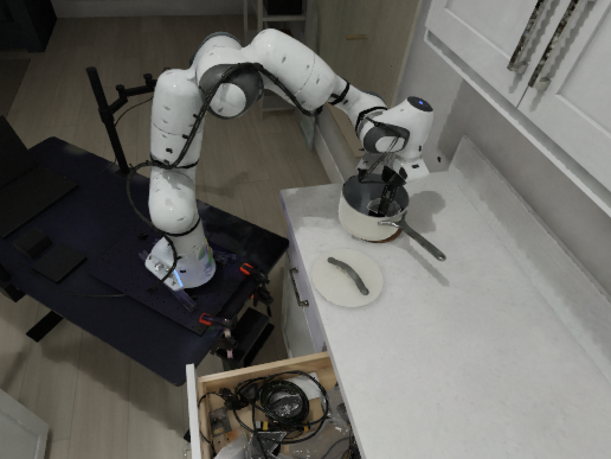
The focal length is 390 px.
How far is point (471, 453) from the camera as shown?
31.73 inches

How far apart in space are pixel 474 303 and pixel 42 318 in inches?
79.39

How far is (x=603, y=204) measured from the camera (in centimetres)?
61.4

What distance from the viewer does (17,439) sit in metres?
1.320

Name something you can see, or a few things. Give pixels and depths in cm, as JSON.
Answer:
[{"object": "drawer", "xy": [323, 364], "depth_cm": 107.4}]

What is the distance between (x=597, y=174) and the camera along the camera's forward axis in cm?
59.6

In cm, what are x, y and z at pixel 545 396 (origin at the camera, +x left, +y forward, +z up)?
(-55.7, 90.4, -38.9)

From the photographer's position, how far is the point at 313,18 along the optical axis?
8.402ft

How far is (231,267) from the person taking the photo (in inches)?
50.13

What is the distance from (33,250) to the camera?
4.094 feet

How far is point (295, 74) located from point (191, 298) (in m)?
0.710

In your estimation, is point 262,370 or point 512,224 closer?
point 262,370

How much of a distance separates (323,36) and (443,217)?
1.803 m

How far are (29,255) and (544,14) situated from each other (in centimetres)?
147.8

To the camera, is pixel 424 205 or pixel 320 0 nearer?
pixel 424 205

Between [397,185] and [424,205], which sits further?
[424,205]

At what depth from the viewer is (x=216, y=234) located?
1382mm

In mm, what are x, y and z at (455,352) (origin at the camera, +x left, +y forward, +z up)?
(-370, 963, -306)
